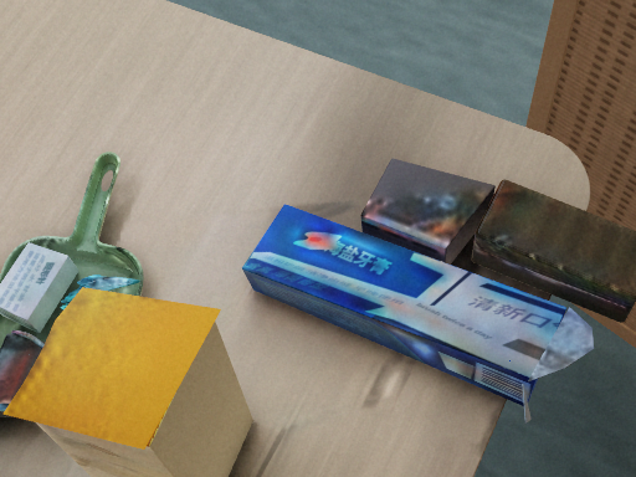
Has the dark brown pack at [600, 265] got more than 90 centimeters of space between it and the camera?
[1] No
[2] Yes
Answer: [1]
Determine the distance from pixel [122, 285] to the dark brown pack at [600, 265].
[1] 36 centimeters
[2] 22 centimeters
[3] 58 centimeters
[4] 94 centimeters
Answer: [1]
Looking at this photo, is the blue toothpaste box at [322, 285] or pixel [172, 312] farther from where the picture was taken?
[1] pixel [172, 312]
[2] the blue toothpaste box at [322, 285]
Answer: [2]
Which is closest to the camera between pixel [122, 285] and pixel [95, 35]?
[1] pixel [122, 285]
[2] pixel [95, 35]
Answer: [1]
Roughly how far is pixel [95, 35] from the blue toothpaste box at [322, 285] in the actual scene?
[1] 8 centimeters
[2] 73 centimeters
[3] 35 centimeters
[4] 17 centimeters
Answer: [3]
